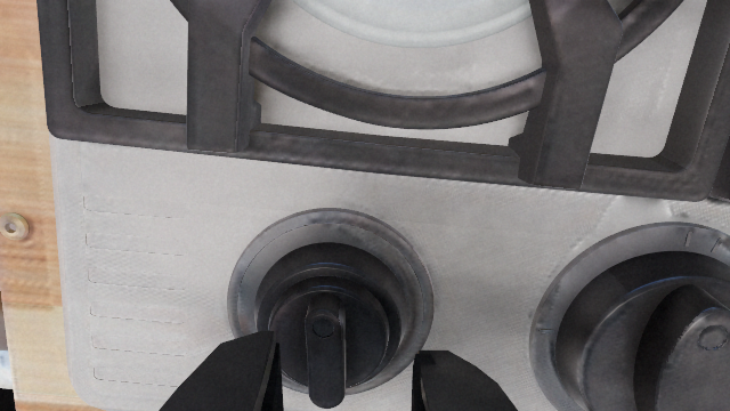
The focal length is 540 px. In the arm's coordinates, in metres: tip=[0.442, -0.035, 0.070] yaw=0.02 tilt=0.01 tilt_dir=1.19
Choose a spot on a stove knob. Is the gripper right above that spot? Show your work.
Stove knob: at (305, 291)
Where the gripper would land: (350, 335)
Offset right in the image ≈ -0.009 m
Offset up in the image ≈ 0.010 m
Image right, in the arm's axes = (cos(yaw), sin(yaw)) = (cos(0.02), sin(0.02)) = (1.000, 0.020)
Image up, in the arm's axes = (-sin(yaw), cos(yaw)) = (-0.020, 1.000)
Move = offset right × image right + offset up × image up = -0.009 × (1.000, 0.020) + 0.010 × (-0.020, 1.000) = (-0.009, 0.010) m
Target = tip + move = (0.442, -0.035) + (-0.009, 0.010) = (0.433, -0.025) m
Distance to move = √((-0.009)² + 0.010²) = 0.013 m
Lined up (within 0.02 m)? 0.013 < 0.02, so yes
